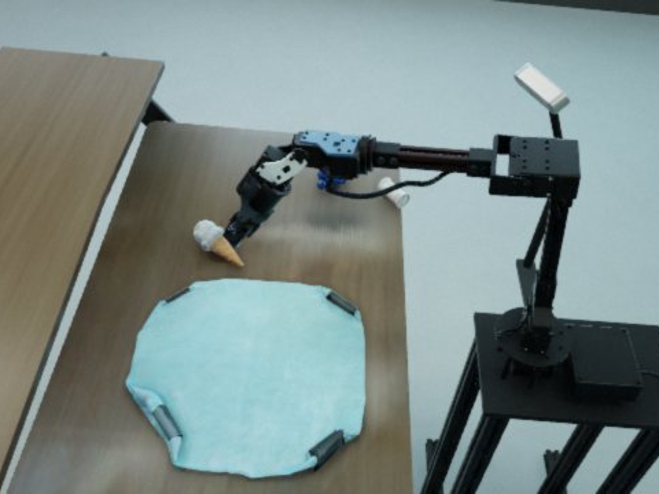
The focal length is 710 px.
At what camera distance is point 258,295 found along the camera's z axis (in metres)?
1.04

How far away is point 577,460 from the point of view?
1363 mm

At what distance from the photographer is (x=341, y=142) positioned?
2.716 feet

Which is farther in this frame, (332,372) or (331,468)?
(332,372)

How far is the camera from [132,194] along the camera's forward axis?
118.9 cm

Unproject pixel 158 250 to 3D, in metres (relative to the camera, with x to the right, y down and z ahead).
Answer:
(-0.264, 0.005, 1.100)

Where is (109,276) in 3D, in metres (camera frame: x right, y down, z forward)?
(-0.327, 0.044, 1.053)

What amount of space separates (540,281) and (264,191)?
1.201 feet

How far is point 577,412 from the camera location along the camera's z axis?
1011 millimetres

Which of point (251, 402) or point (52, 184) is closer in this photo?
point (251, 402)

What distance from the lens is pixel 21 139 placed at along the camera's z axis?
106.5 centimetres

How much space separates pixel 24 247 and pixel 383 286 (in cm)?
50.8

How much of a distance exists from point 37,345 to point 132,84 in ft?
1.81

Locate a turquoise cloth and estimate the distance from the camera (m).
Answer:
(256, 406), 0.908 m

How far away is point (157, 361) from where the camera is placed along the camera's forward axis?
37.29 inches

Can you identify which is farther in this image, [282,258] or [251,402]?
[282,258]

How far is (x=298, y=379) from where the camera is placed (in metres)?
0.94

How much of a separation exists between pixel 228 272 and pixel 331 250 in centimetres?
16.8
